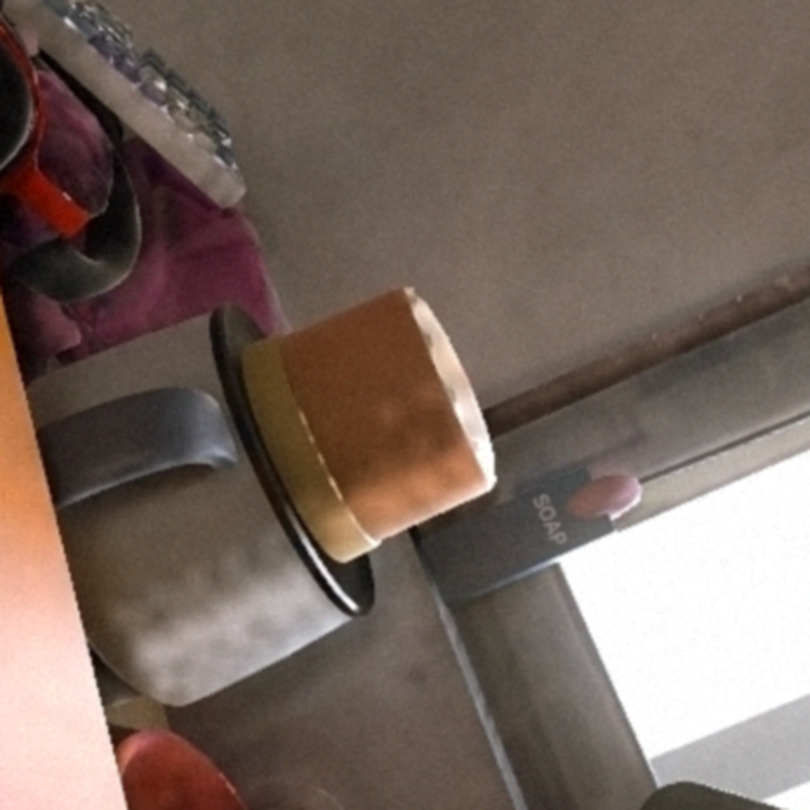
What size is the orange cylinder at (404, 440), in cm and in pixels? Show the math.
True span ≈ 10.5 cm
Endpoints: (345, 310), (437, 513)
Apparent span = sqrt((437 - 345)^2 + (513 - 310)^2) = 223 px
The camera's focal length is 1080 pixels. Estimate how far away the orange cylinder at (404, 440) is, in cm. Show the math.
Distance = focal length * true span / apparent span = 1080 * 10.5 / 223 = 50.9 cm
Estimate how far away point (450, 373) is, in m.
0.487
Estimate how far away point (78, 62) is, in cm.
62.9
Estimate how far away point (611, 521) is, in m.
0.675
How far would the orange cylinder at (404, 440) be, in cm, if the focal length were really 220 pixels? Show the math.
Distance = focal length * true span / apparent span = 220 * 10.5 / 223 = 10.4 cm
